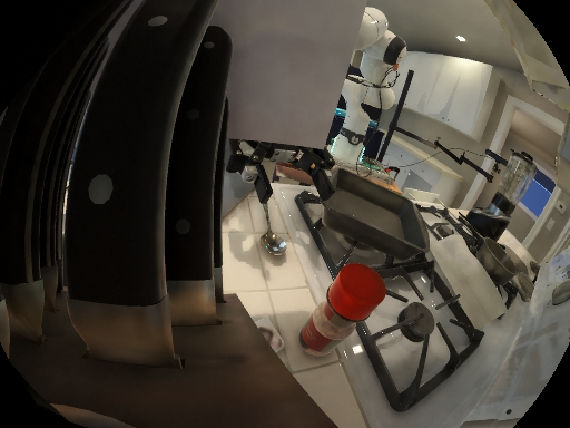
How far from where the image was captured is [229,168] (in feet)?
0.743

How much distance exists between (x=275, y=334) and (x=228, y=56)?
0.764 feet

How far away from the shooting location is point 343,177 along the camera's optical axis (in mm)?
509

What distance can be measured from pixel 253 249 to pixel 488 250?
0.598m

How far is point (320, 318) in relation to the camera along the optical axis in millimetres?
177

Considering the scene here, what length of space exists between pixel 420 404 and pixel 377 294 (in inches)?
8.30

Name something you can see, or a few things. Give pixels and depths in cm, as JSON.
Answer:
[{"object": "grate", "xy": [393, 396], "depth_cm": 16.6}, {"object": "red capped spice jar", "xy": [323, 337], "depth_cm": 17.4}, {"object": "kitchen knife", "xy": [125, 139], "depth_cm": 2.9}, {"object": "dark baking tray", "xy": [385, 214], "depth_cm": 47.5}]

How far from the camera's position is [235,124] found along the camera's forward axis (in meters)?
0.124

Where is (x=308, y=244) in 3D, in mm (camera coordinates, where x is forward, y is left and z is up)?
(372, -42, -53)

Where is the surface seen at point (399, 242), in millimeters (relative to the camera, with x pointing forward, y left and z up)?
(324, -191, -47)

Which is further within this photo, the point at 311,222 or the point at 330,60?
the point at 311,222

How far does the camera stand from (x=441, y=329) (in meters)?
0.235

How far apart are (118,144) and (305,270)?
30.9cm

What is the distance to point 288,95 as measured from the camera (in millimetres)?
120

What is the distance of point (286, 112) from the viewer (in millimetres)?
126

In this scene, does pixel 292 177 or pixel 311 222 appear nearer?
pixel 311 222

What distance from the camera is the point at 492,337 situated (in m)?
0.250

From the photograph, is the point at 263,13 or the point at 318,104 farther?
the point at 318,104
